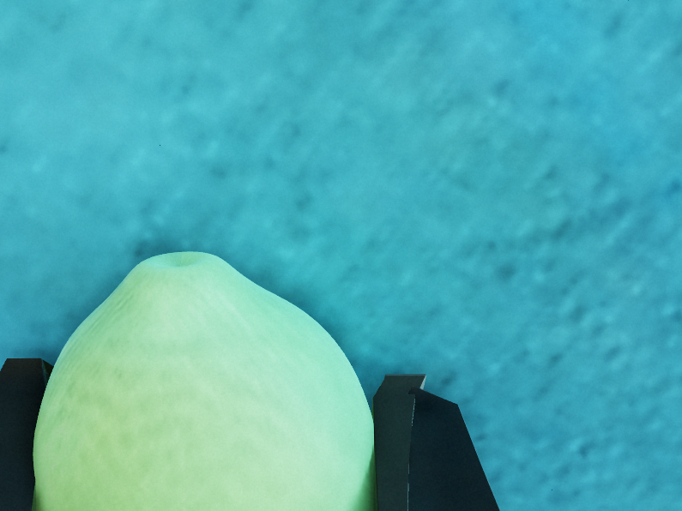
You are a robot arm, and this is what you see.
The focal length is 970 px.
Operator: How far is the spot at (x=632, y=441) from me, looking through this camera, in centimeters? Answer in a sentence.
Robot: Measured from the camera, the spot at (x=632, y=441) is 14.3 cm away.
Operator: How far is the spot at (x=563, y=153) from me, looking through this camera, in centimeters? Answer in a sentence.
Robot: Measured from the camera, the spot at (x=563, y=153) is 12.9 cm away.
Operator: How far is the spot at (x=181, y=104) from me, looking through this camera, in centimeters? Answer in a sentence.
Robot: Measured from the camera, the spot at (x=181, y=104) is 12.5 cm away.
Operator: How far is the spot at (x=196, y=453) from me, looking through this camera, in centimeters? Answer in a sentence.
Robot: Measured from the camera, the spot at (x=196, y=453) is 9.9 cm away.
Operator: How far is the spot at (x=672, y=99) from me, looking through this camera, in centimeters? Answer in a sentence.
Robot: Measured from the camera, the spot at (x=672, y=99) is 12.7 cm away.
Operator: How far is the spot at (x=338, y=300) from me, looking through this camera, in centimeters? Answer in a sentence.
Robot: Measured from the camera, the spot at (x=338, y=300) is 13.5 cm away.
